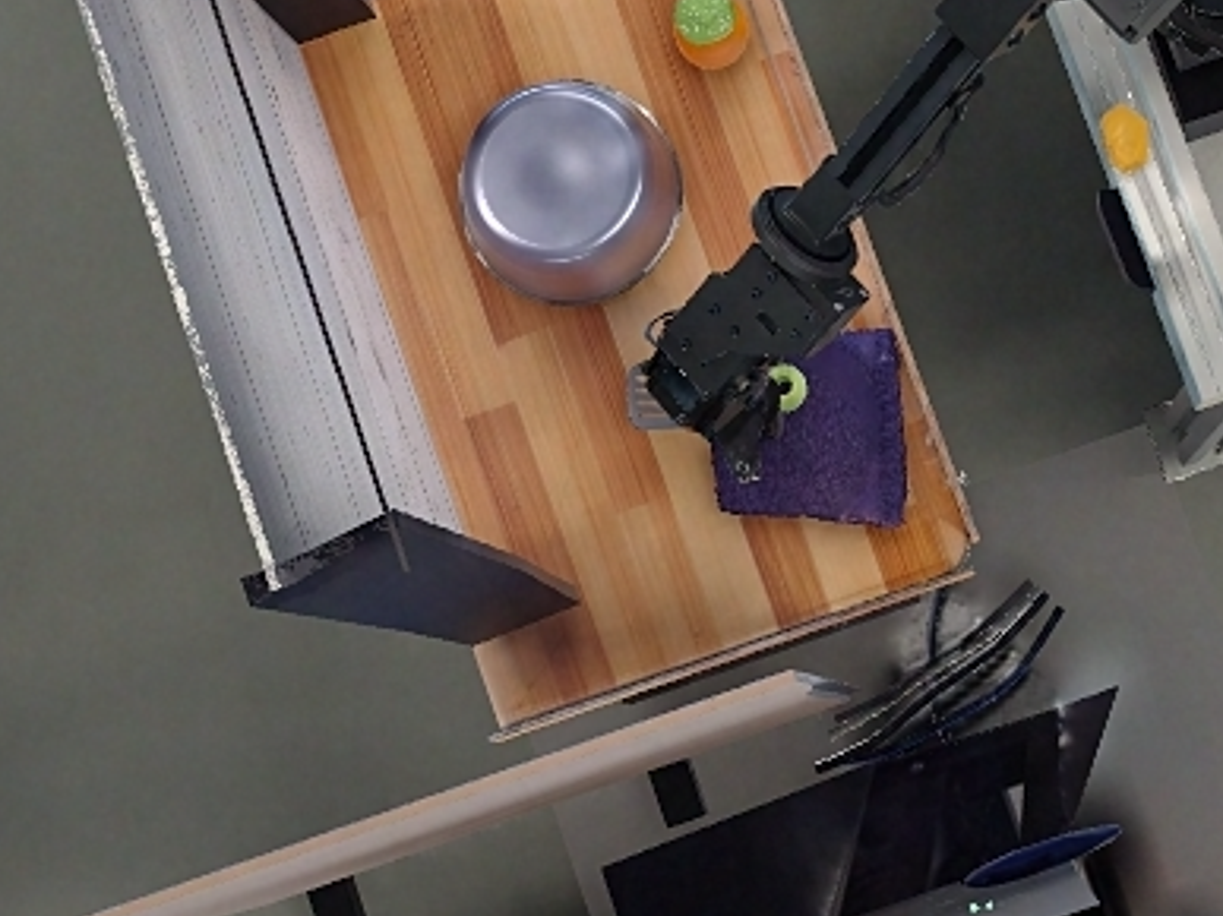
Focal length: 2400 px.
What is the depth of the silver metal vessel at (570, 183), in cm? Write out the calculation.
Physical size: about 11.7 cm
Endpoints: (570, 79), (570, 306)
Apparent size = 306 - 79 = 227 px
Distance from the camera = focal length * physical size / apparent size = 2400 * 11.7 / 227 = 123.7 cm
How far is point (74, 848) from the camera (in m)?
1.79
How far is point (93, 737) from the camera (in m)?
1.80
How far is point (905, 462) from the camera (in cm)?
124.9
